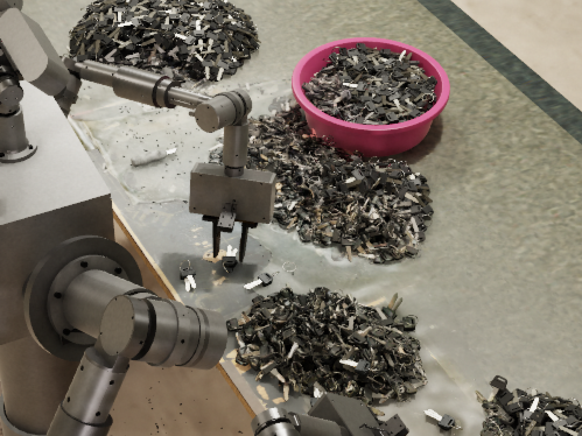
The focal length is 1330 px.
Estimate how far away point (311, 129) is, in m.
2.739
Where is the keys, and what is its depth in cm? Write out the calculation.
Location: (153, 13)
Edges: (87, 12), (257, 48)
Apparent span = sqrt((257 - 87)**2 + (48 - 12)**2) = 174 px
Real span ~ 39.2 cm
Depth = focal length * real span / apparent span = 1330 * 39.2 / 174 = 299.6 cm
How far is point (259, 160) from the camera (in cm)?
267.7
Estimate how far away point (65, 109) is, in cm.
245.0
